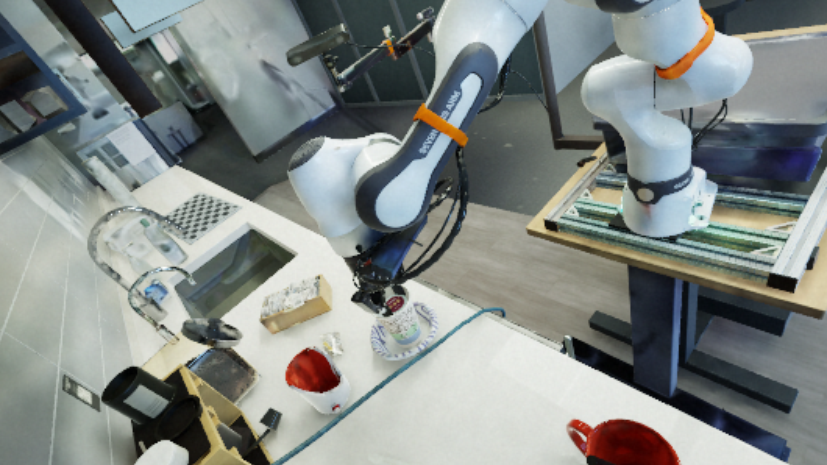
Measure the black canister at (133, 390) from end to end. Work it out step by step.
Real span ≈ 10.4 cm
Edge pixels: (116, 376), (163, 413)
Span in pixels = sqrt((163 - 116)^2 + (413 - 376)^2) = 60 px
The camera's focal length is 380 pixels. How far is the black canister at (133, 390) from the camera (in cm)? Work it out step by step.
Distance = focal length * real span / span in pixels = 380 * 10.4 / 60 = 65.9 cm
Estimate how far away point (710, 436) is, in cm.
48.9
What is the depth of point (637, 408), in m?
0.545
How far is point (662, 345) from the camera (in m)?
1.083
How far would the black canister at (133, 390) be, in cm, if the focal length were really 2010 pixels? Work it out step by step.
Distance = focal length * real span / span in pixels = 2010 * 10.4 / 60 = 348.4 cm
